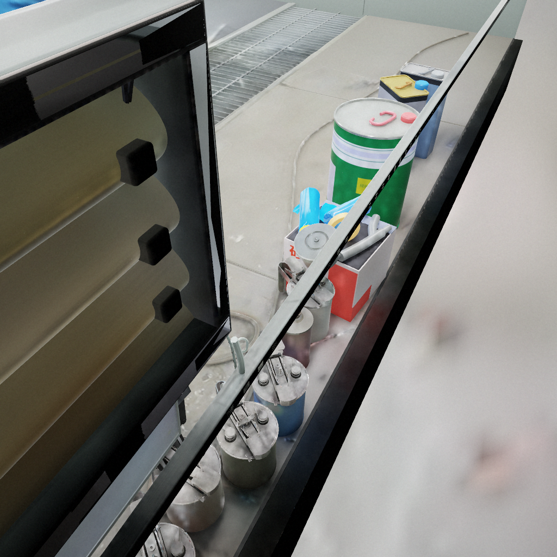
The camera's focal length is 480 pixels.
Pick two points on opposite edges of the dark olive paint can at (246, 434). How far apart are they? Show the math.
Actual span ≈ 17.2 cm
Endpoints: (243, 488), (249, 401)
Apparent span = √((249 − 243)² + (488 − 401)²) = 87 px
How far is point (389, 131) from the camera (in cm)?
128.8
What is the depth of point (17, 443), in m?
0.298
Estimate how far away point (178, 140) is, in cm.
32.4
